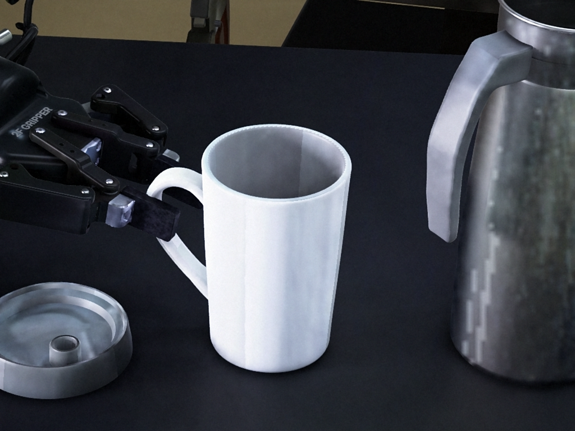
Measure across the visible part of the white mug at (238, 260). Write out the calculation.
Physical size ≈ 14.0 cm
Edges: (227, 360), (255, 125)
Size in the image = sqrt((255 - 227)^2 + (360 - 125)^2) = 237 px
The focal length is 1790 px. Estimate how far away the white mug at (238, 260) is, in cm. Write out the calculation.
Depth = focal length * physical size / size in the image = 1790 * 14.0 / 237 = 105.7 cm
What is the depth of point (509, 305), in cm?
102.9
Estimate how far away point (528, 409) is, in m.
1.036
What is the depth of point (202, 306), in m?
1.112
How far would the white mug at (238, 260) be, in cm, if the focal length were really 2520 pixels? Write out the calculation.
Depth = focal length * physical size / size in the image = 2520 * 14.0 / 237 = 148.9 cm
